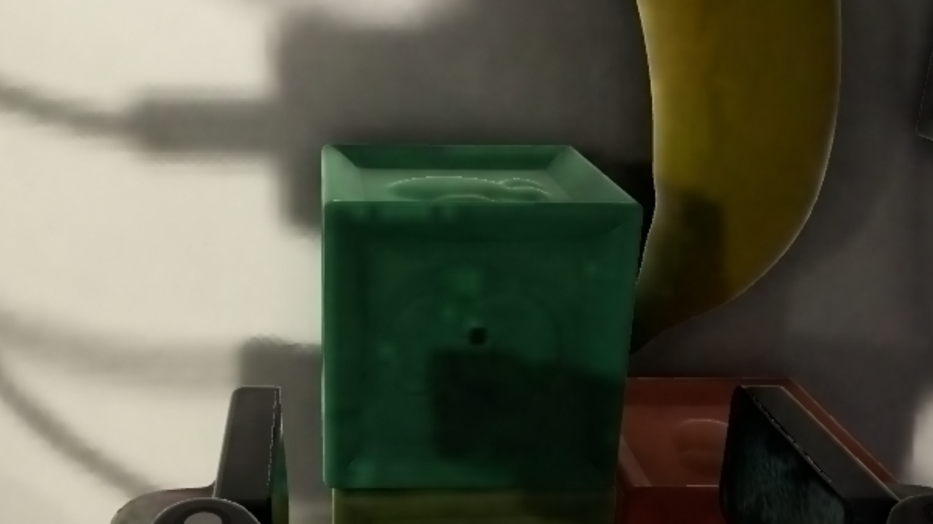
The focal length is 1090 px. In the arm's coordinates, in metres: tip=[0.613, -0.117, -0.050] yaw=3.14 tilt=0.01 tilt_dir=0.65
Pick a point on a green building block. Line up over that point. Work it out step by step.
Green building block: pixel (528, 251)
Where the gripper would land: (471, 361)
Gap right in the picture ≈ 0.009 m
Gap up in the picture ≈ 0.020 m
Picture right, in the arm's axes = (cos(yaw), sin(yaw)) = (cos(3.14), sin(3.14)) = (-1.000, 0.002)
Picture up, in the arm's axes = (-sin(yaw), cos(yaw)) = (-0.002, -1.000)
Move = gap right · picture right + gap up · picture up = 0.009 · (-1.000, 0.002) + 0.020 · (-0.002, -1.000) = (-0.009, -0.020) m
Goal = tip + move = (0.613, -0.117) + (-0.009, -0.020) = (0.604, -0.137) m
Length of the move = √((-0.009)² + (-0.020)²) = 0.022 m
Lined up before moving (within 0.02 m)? 0.022 ≥ 0.02, so no
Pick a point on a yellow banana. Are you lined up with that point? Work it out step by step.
Yellow banana: pixel (718, 166)
Where the gripper would land: (471, 361)
Gap right in the picture ≈ 0.048 m
Gap up in the picture ≈ 0.030 m
Picture right, in the arm's axes = (cos(yaw), sin(yaw)) = (cos(3.14), sin(3.14)) = (-1.000, 0.002)
Picture up, in the arm's axes = (-sin(yaw), cos(yaw)) = (-0.002, -1.000)
Move = gap right · picture right + gap up · picture up = 0.048 · (-1.000, 0.002) + 0.030 · (-0.002, -1.000) = (-0.048, -0.030) m
Goal = tip + move = (0.613, -0.117) + (-0.048, -0.030) = (0.565, -0.147) m
Length of the move = √((-0.048)² + (-0.030)²) = 0.057 m
Lined up (within 0.02 m)? 0.057 ≥ 0.02, so no
